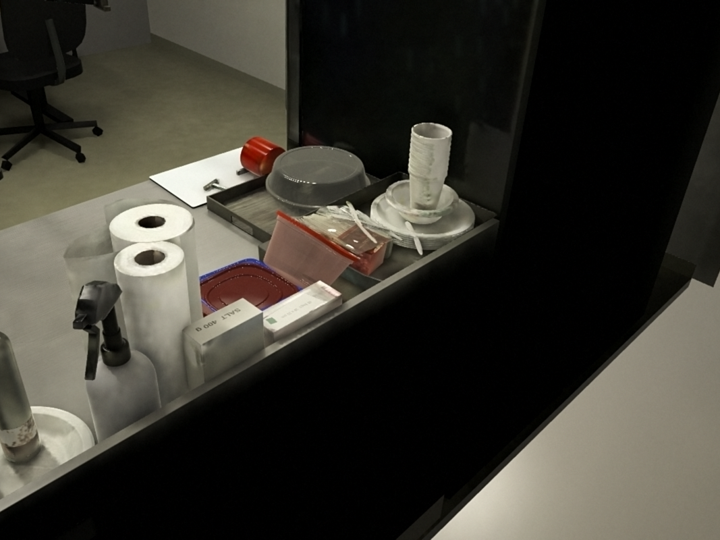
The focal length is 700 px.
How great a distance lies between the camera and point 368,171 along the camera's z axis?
5.885 feet

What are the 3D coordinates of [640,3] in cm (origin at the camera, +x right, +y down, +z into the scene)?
(65.6, -62.2, 162.2)

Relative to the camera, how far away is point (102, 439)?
102.2 cm

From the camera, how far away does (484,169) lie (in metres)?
1.531

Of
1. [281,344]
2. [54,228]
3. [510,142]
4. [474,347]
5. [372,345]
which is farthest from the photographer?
[474,347]

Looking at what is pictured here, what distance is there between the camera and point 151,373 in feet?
3.285

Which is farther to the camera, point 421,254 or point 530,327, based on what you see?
point 530,327

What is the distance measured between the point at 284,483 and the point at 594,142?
3.702 feet

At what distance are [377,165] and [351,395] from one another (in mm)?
645

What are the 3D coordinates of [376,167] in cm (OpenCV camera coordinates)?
(4.1, -26.0, 176.9)

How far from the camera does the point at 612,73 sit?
1670mm

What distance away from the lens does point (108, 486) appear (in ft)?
3.168

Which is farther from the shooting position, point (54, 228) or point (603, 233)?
point (603, 233)

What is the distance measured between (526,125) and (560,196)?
34.8 cm

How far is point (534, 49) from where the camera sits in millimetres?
1356

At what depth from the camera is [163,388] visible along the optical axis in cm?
107.0

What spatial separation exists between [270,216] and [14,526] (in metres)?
0.917
